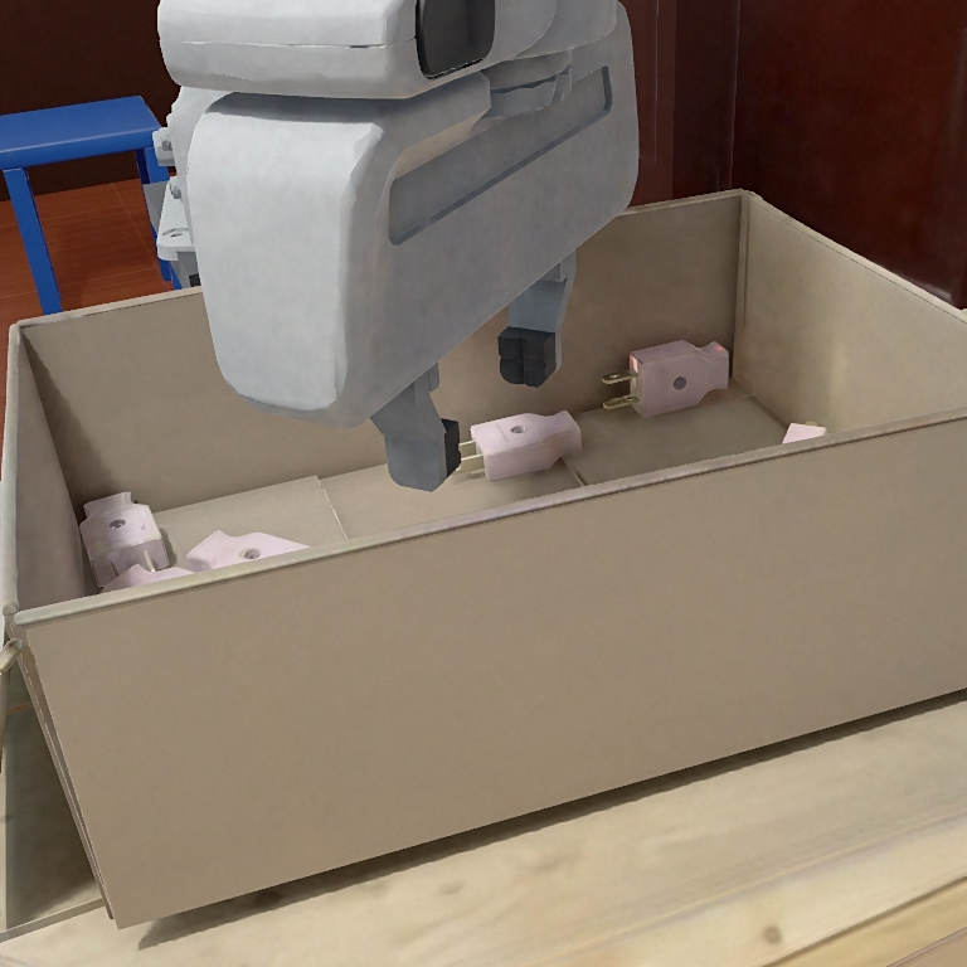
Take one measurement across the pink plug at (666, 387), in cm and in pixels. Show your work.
Physical span ≈ 2.9 cm
Edges: (658, 346), (672, 410)
Apparent span = √((672 − 658)² + (410 − 346)²) = 66 px
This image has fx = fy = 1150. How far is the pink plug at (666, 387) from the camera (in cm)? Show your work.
Distance from the camera = focal length × physical span / apparent span = 1150 × 2.9 / 66 = 50.5 cm
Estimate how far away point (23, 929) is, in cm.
31.1
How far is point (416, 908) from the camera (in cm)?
30.7
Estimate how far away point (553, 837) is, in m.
0.324
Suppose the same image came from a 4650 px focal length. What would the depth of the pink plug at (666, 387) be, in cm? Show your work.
Distance from the camera = focal length × physical span / apparent span = 4650 × 2.9 / 66 = 204.3 cm
